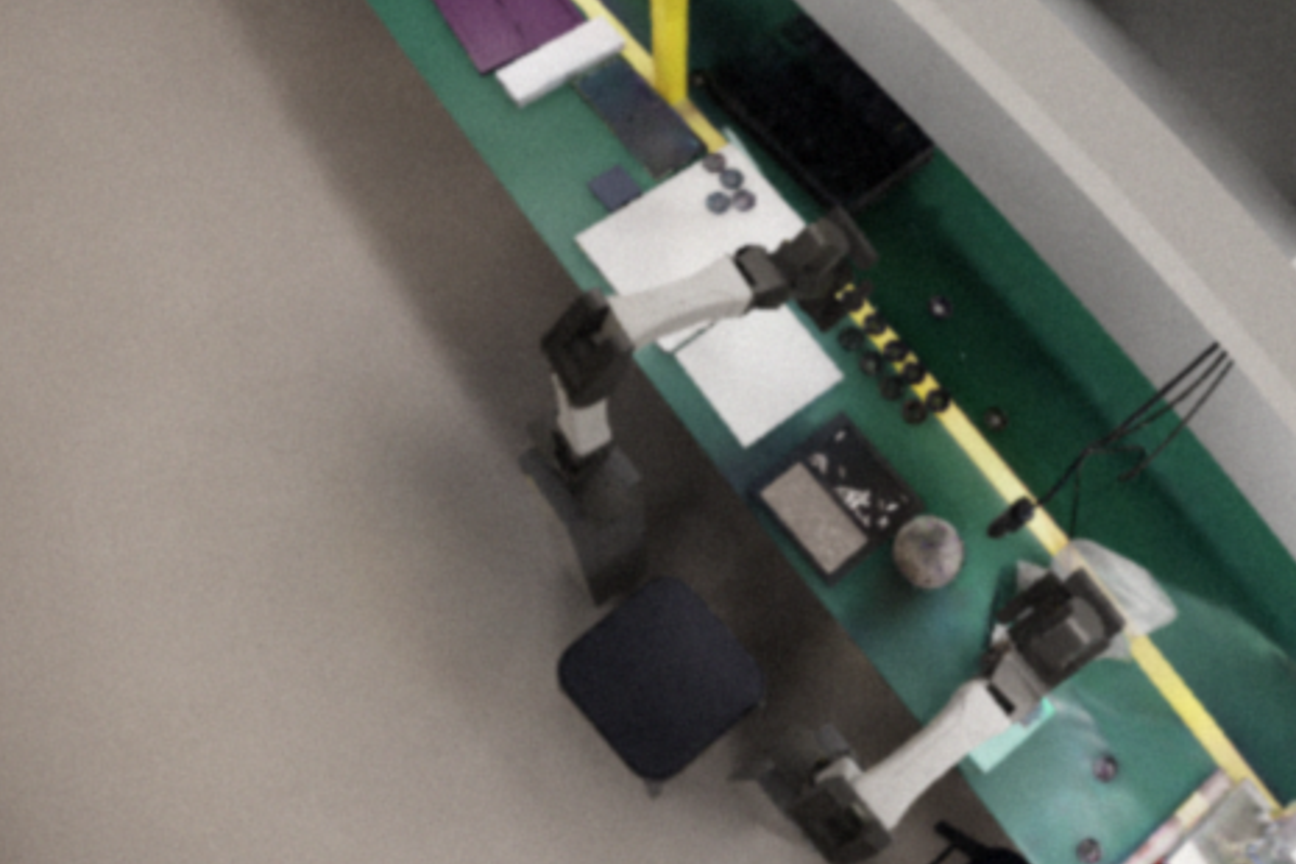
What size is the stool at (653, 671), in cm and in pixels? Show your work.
Real span ≈ 29.6 cm
Opposite edges: (606, 616), (716, 743)
Apparent span = √((716 - 606)² + (743 - 616)²) = 168 px
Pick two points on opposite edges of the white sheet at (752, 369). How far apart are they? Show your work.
Real span ≈ 19.7 cm
Opposite edges: (710, 401), (805, 331)
Apparent span = √((805 - 710)² + (401 - 331)²) = 118 px
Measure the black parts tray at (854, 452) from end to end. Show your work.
Real span ≈ 20.3 cm
Opposite edges: (794, 449), (879, 548)
Apparent span = √((879 - 794)² + (548 - 449)²) = 130 px
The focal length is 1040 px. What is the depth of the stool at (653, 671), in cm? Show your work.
Distance = focal length · real span / apparent span = 1040 · 29.6 / 168 = 183.2 cm
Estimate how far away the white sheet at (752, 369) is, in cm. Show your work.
Distance = focal length · real span / apparent span = 1040 · 19.7 / 118 = 173.6 cm
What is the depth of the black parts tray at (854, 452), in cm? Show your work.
Distance = focal length · real span / apparent span = 1040 · 20.3 / 130 = 162.4 cm
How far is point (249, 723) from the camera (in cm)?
205.2
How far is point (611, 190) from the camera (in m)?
1.769
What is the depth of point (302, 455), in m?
2.301
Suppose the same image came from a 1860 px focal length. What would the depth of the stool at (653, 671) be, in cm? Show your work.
Distance = focal length · real span / apparent span = 1860 · 29.6 / 168 = 327.7 cm
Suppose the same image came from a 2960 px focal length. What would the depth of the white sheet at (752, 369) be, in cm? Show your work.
Distance = focal length · real span / apparent span = 2960 · 19.7 / 118 = 494.2 cm
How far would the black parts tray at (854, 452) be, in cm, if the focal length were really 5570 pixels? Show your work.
Distance = focal length · real span / apparent span = 5570 · 20.3 / 130 = 869.8 cm
